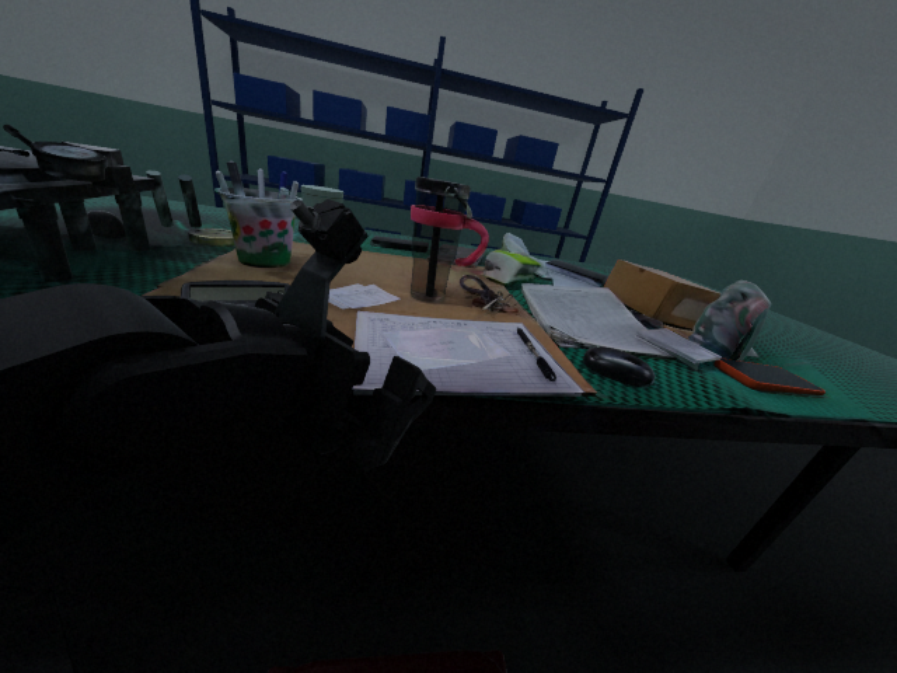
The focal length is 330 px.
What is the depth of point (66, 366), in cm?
10.6
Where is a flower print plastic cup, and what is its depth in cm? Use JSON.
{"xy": [258, 247], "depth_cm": 59.5}
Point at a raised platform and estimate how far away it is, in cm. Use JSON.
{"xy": [83, 167], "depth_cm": 38.2}
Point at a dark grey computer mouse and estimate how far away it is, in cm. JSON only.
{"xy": [634, 370], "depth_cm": 45.5}
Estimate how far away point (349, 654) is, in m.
0.735
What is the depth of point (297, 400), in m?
0.190
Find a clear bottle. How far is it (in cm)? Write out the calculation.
Location: (437, 254)
Opposite edges: (412, 246), (486, 246)
Apparent size = 486 - 412 = 74 px
Actual size ≈ 12.8 cm
Depth = focal length * actual size / apparent size = 330 * 12.8 / 74 = 57.1 cm
